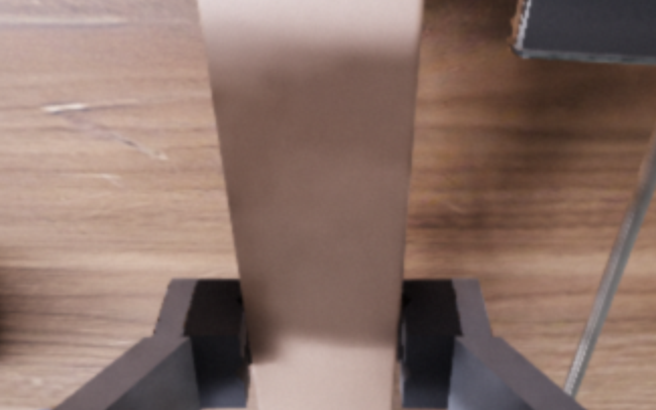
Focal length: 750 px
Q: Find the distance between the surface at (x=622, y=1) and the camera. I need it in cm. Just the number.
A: 8.4
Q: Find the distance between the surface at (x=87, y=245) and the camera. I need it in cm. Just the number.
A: 25.3
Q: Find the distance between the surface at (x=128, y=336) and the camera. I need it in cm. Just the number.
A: 29.0
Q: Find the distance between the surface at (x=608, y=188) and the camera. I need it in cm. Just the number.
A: 22.9
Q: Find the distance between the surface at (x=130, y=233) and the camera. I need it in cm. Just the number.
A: 24.8
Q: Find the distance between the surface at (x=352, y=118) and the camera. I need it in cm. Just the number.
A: 10.0
